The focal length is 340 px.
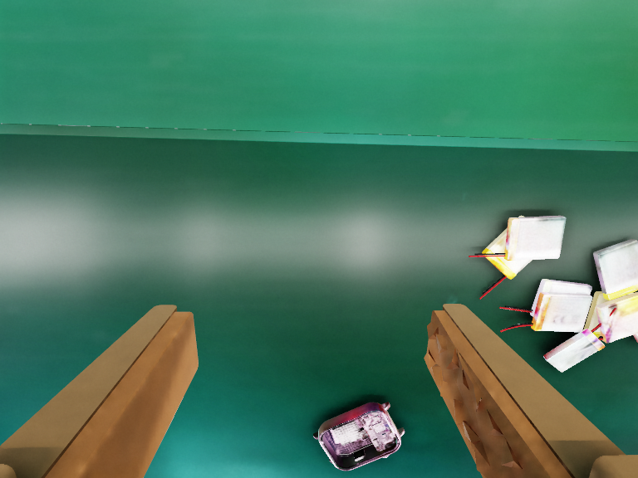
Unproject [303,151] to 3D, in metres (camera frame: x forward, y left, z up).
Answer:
(0.164, 0.007, 0.042)

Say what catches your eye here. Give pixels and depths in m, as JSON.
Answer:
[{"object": "electronic component", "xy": [360, 441], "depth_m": 0.212}, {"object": "white battery", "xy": [567, 359], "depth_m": 0.191}]

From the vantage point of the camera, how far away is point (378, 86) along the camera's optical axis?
157 millimetres

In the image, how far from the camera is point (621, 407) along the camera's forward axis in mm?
212

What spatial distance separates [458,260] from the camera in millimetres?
182

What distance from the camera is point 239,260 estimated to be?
17.9 centimetres

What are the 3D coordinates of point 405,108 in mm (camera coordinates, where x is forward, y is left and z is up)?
(160, -41, 61)

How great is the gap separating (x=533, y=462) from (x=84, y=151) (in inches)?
7.67

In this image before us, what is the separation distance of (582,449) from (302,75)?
157mm

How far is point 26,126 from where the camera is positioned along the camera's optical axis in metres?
0.158

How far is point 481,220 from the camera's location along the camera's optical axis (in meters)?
0.176

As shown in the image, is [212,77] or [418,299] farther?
[418,299]

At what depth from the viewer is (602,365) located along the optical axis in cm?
20.3

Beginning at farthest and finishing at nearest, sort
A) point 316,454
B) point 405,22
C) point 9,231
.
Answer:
point 316,454, point 9,231, point 405,22

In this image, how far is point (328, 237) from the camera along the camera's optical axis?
0.579 ft

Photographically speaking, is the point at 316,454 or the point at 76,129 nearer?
the point at 76,129

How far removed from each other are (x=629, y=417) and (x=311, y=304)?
8.44 inches

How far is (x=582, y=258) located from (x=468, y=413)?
0.591 ft
